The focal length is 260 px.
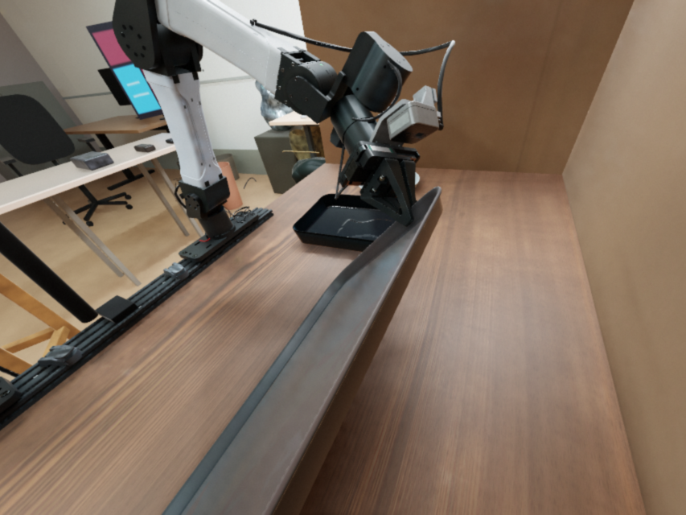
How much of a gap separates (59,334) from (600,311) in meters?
1.490

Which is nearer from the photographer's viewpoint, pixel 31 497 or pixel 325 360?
pixel 325 360

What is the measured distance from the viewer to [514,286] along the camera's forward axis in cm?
42.6

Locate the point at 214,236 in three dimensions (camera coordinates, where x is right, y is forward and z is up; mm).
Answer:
(-297, 649, 48)

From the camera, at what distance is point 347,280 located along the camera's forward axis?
457 millimetres

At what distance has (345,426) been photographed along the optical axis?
1.048 ft

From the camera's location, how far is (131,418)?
0.386 meters

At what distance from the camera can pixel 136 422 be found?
0.379 m

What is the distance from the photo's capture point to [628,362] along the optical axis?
0.890 feet

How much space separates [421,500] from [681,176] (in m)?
0.441

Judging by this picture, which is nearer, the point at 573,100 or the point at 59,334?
the point at 573,100

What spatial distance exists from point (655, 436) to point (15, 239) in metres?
0.811

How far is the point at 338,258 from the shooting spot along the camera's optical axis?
0.573 m

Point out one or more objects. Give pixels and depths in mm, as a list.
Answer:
- large dark grey tray (329, 370): 202 mm

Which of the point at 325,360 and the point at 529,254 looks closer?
the point at 325,360

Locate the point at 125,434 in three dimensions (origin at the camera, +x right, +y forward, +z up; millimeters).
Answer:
(-279, 370, -232)

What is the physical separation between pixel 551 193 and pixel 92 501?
978 mm

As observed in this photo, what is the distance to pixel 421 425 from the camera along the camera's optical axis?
0.302 metres
